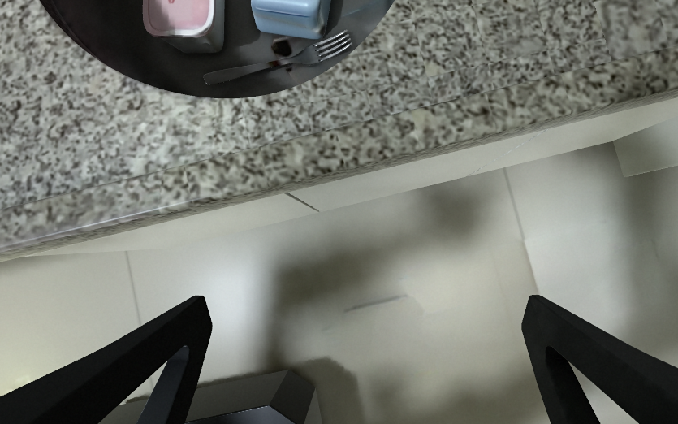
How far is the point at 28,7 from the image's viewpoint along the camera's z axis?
0.919 ft

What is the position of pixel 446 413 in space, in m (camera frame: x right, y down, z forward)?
(0.303, 0.564, 0.994)

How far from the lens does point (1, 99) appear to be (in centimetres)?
27.6

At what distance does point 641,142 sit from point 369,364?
0.948m

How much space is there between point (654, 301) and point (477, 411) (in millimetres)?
591

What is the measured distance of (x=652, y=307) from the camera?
973mm

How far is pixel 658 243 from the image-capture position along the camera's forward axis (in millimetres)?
984

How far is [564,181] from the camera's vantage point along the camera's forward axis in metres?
1.014

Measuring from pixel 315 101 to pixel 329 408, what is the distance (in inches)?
38.82

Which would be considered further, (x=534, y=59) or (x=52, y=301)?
(x=52, y=301)

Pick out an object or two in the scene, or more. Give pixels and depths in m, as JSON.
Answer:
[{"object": "steel fork", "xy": [212, 78], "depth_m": 0.397}]

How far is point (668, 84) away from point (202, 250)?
3.494ft

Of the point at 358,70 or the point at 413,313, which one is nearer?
the point at 358,70

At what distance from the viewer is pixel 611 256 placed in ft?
3.249

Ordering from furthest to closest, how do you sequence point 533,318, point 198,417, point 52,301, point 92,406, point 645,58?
point 52,301
point 198,417
point 645,58
point 533,318
point 92,406

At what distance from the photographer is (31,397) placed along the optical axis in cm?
6.5

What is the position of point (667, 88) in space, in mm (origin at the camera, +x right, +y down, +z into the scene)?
(217, -82, 225)

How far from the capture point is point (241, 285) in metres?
1.060
